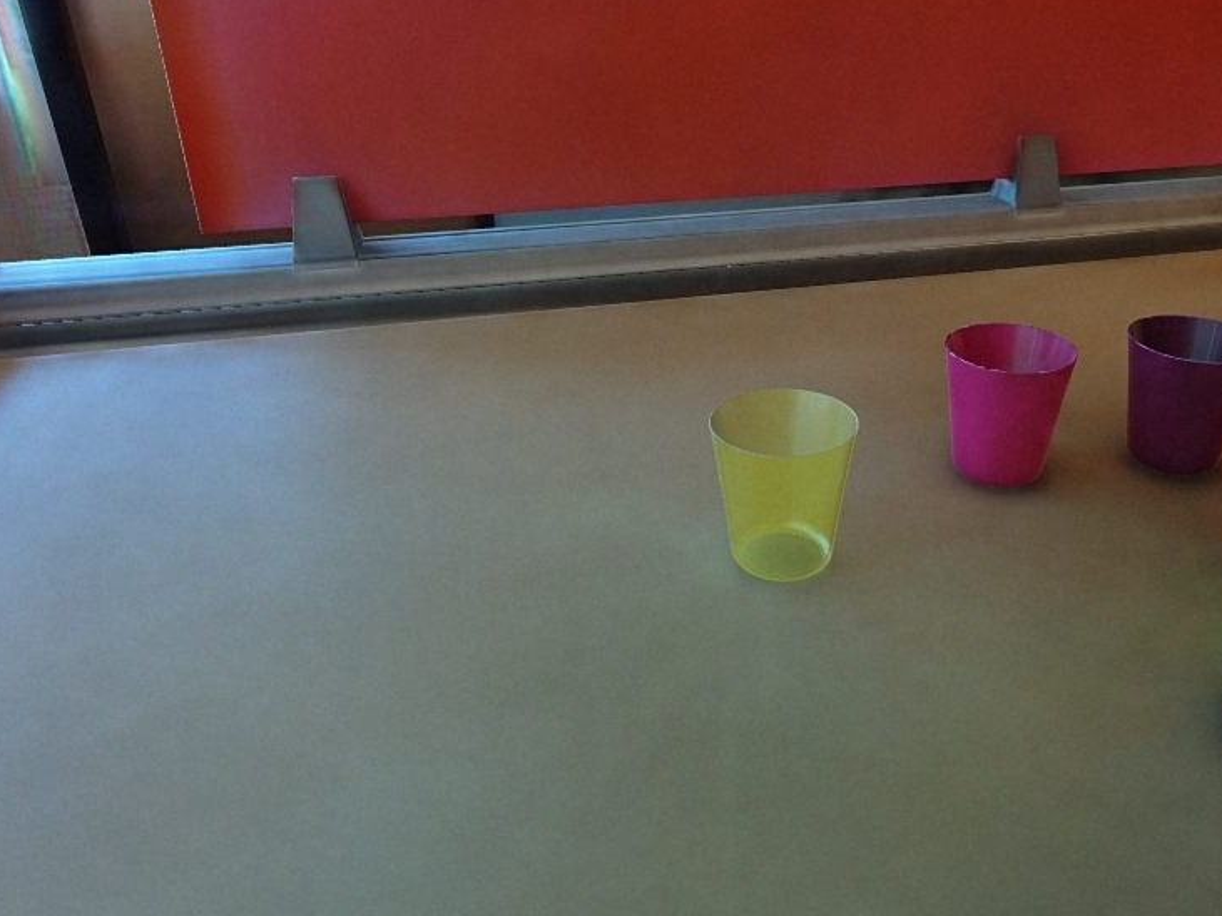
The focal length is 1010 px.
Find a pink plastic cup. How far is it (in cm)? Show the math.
Position in the image: (1000, 361)
Endpoints: (1011, 324), (1011, 486)
Span in the image = 486 − 324 = 162 px
Real span ≈ 10.5 cm
Distance from the camera = focal length × real span / span in the image = 1010 × 10.5 / 162 = 65.5 cm
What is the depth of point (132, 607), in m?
0.52
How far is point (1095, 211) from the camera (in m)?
1.04
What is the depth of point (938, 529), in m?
0.58
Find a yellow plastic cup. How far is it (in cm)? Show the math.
Position in the image: (799, 503)
Endpoints: (784, 387), (784, 581)
Span in the image = 581 − 387 = 194 px
Real span ≈ 10.6 cm
Distance from the camera = focal length × real span / span in the image = 1010 × 10.6 / 194 = 55.2 cm
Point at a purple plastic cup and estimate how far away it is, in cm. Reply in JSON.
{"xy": [1189, 365], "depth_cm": 59.4}
